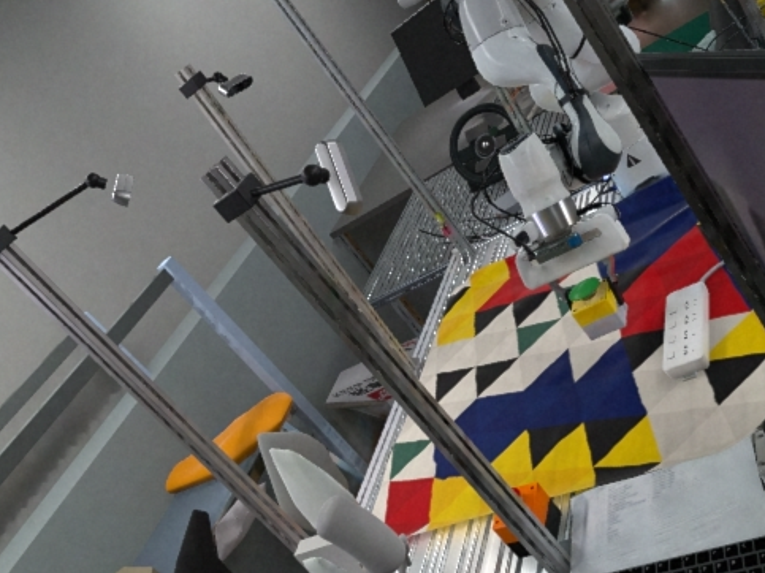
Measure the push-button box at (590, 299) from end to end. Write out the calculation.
True size: about 10.6 cm
Opposite edges: (577, 283), (615, 330)
Size in the image = sqrt((615 - 577)^2 + (330 - 283)^2) = 60 px
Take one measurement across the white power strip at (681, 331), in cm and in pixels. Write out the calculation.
True size: about 7.6 cm
Opposite edges: (665, 331), (709, 331)
Size in the image = 709 - 665 = 44 px
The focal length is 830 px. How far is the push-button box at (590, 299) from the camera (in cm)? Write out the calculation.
Distance = focal length * true size / size in the image = 830 * 10.6 / 60 = 146.6 cm
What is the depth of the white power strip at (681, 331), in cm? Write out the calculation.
Distance = focal length * true size / size in the image = 830 * 7.6 / 44 = 143.4 cm
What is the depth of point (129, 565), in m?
2.449
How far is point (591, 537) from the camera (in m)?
1.216
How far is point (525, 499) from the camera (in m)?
1.268
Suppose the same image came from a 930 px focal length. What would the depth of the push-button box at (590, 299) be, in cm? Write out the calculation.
Distance = focal length * true size / size in the image = 930 * 10.6 / 60 = 164.3 cm
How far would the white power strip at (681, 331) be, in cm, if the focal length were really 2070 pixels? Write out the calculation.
Distance = focal length * true size / size in the image = 2070 * 7.6 / 44 = 357.5 cm
